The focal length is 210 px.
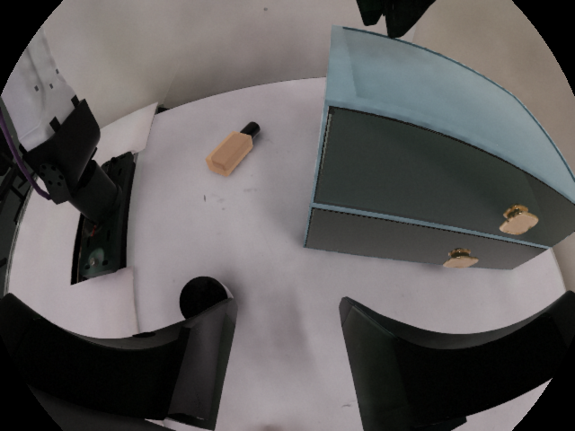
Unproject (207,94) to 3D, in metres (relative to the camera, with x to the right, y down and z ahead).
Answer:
(-0.191, -0.288, 0.430)

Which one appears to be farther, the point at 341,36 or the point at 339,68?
the point at 341,36

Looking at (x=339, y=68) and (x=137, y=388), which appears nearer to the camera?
(x=137, y=388)

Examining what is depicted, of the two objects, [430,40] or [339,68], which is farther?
[430,40]

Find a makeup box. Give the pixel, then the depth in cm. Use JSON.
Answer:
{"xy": [424, 172], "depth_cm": 10.0}

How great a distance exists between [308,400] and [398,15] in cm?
31.2

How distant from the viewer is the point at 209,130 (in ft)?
1.05

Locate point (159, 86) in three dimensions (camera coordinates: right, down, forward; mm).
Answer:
(-286, -288, 358)

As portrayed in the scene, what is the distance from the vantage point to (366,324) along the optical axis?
0.08 m

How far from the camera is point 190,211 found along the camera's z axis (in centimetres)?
24.2

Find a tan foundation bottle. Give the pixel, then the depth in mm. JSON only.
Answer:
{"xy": [222, 166], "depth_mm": 250}

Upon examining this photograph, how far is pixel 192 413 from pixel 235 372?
0.445 ft

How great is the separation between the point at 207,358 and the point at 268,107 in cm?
38.1

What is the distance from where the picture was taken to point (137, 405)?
27 millimetres

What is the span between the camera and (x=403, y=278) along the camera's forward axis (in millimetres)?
199

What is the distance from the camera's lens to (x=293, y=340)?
0.17 meters

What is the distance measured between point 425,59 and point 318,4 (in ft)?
1.14

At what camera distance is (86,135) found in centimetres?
14.0

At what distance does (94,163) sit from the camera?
0.18m
